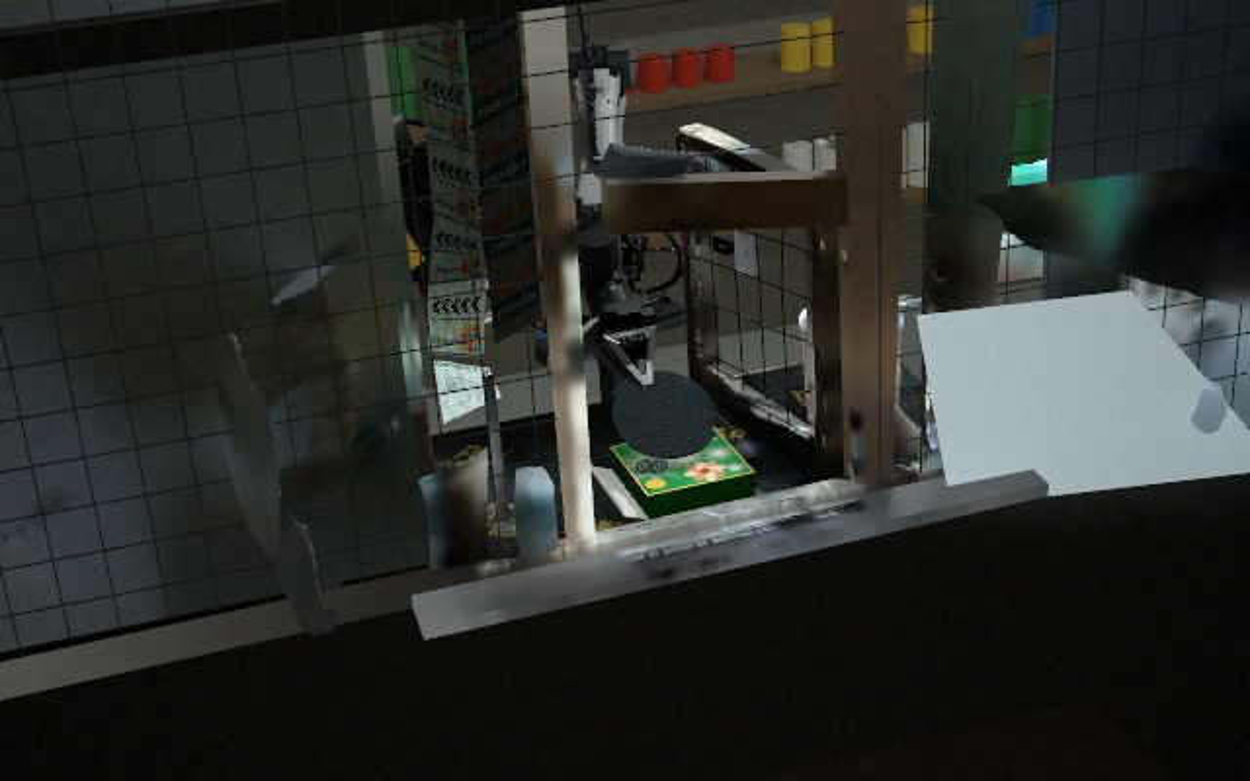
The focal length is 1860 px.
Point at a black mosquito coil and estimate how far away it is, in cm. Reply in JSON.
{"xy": [649, 424], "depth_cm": 221.9}
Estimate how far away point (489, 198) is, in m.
1.949
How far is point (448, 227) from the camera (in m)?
1.967
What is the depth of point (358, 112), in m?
1.863
